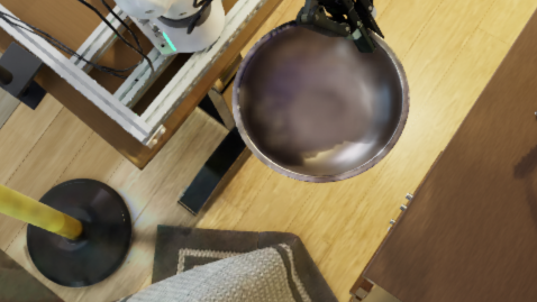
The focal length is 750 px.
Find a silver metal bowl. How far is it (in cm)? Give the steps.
Position in the image: (321, 111)
Edges: (232, 94), (408, 111)
Span in pixels = √((408 - 232)² + (111 - 94)²) = 177 px
Real span ≈ 19.6 cm
Depth = focal length × real span / span in pixels = 750 × 19.6 / 177 = 83.1 cm
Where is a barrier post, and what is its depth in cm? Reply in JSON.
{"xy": [61, 243], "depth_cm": 234.9}
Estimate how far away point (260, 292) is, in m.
2.130
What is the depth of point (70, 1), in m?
1.689
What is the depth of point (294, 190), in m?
2.336
